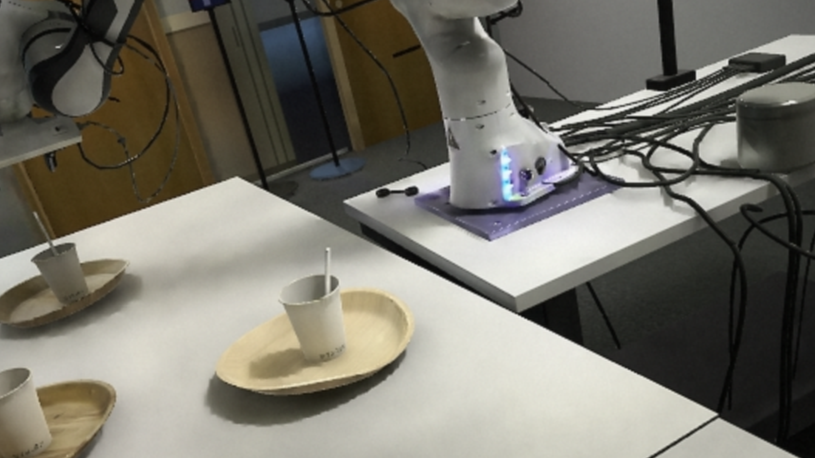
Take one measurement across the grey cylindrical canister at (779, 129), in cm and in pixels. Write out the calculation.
True span: about 13.8 cm
Edges: (779, 83), (779, 173)
Apparent span = 173 - 83 = 90 px
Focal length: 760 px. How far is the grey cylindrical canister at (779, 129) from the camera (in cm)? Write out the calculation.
Depth = focal length * true span / apparent span = 760 * 13.8 / 90 = 116.5 cm
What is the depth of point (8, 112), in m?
1.088
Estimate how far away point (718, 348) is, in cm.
167.3
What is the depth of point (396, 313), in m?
0.965
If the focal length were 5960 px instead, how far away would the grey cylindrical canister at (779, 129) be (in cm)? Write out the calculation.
Depth = focal length * true span / apparent span = 5960 * 13.8 / 90 = 913.9 cm
